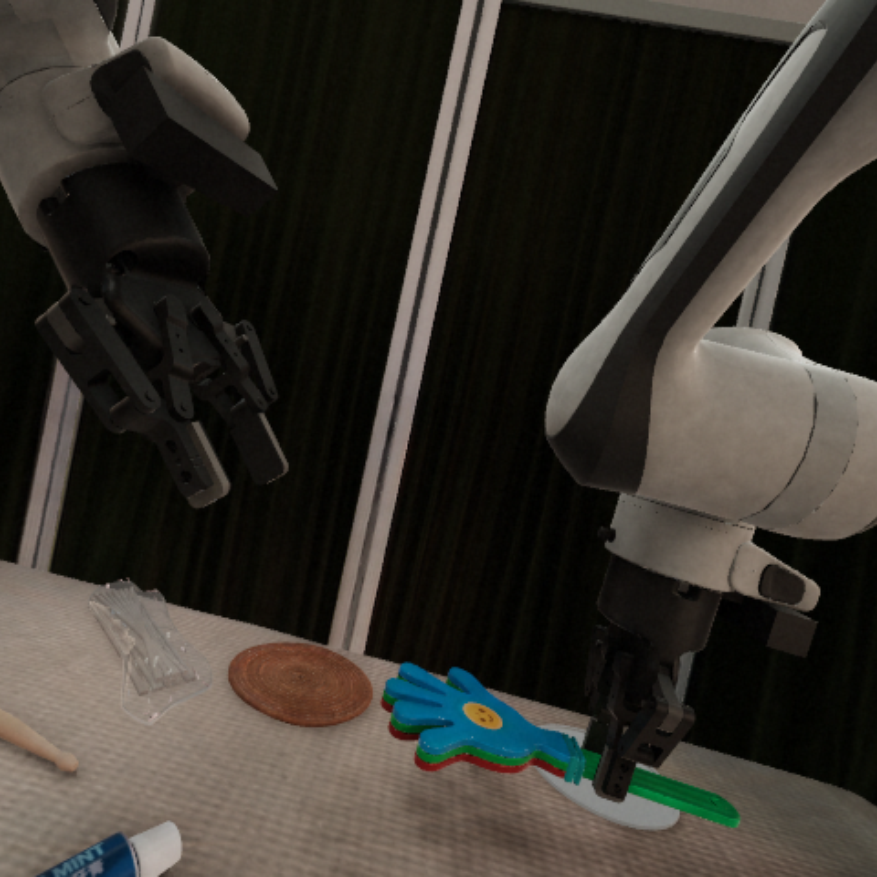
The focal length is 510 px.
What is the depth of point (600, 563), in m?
0.78
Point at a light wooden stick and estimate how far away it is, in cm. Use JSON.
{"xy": [11, 733], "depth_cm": 38.9}
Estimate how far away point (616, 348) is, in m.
0.26
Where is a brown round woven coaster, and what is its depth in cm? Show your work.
Position in the image: (304, 693)
Endpoints: (228, 678), (372, 691)
Size in pixels = √((372 − 228)² + (691 − 678)²) = 145 px
Real size ≈ 15.9 cm
Distance from the camera = focal length × real size / size in pixels = 510 × 15.9 / 145 = 55.9 cm
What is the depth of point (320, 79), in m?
0.81
